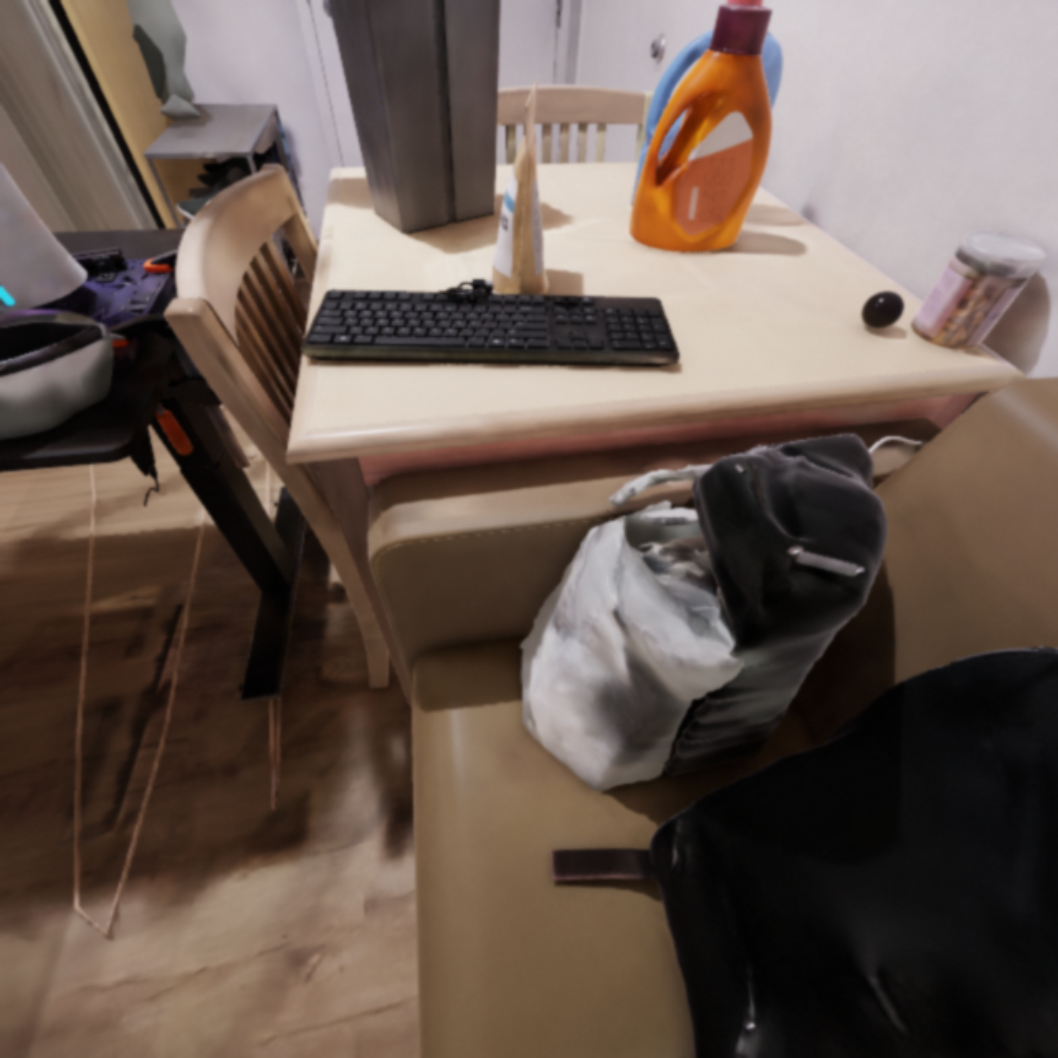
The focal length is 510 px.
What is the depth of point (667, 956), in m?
0.504
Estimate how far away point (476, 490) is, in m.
0.583
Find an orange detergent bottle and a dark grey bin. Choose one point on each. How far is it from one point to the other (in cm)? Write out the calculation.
Orange detergent bottle: pixel (723, 174), depth: about 78.9 cm
Dark grey bin: pixel (425, 149), depth: about 79.3 cm
Offset across the image: about 46.1 cm
Depth offset = 79.3 - 78.9 = 0.4 cm
Straight-line distance = sqrt(offset across the image^2 + depth offset^2) = sqrt(46.1^2 + 0.4^2) = 46.1 cm
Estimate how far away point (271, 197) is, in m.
0.750
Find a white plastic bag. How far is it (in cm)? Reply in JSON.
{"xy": [638, 647], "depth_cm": 45.4}
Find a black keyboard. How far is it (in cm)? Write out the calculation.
Location: (513, 319)
Edges: (314, 318), (669, 325)
Apparent span = sqrt((669 - 314)^2 + (325 - 318)^2) = 355 px
Real span: about 44.4 cm
Depth = focal length * real span / apparent span = 510 * 44.4 / 355 = 63.8 cm
